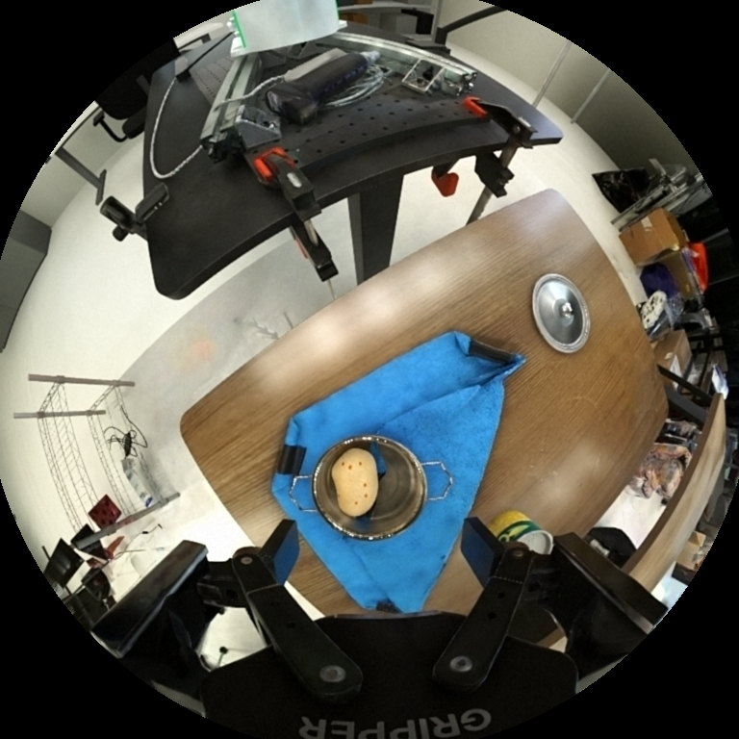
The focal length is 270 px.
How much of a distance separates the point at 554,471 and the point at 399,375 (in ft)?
0.730

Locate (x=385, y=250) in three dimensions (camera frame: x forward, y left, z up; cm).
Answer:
(53.1, -3.4, 25.5)

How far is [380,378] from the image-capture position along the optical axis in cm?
24.8

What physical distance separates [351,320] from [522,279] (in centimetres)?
20.3

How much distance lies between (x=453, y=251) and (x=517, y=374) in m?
0.150

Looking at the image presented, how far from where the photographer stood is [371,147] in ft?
0.663

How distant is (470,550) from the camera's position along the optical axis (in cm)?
9.9

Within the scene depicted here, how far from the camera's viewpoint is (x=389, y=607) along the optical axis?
220 millimetres

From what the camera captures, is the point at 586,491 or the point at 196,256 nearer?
the point at 196,256

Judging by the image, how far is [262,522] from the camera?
23.8 cm

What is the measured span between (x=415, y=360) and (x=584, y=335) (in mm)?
227

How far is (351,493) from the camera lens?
202 mm

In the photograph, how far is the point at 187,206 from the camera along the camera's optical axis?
19.9cm

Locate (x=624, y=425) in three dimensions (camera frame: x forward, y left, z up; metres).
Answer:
(0.249, -0.363, -0.080)

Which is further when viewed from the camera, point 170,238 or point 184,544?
point 170,238

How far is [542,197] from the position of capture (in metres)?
0.273

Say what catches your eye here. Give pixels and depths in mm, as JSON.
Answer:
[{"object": "silver pot lid", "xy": [556, 308], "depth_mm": 255}, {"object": "dark grey cylinder", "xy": [301, 106], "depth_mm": 164}, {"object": "potato", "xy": [358, 482], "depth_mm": 203}]

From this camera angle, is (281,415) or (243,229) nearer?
(243,229)
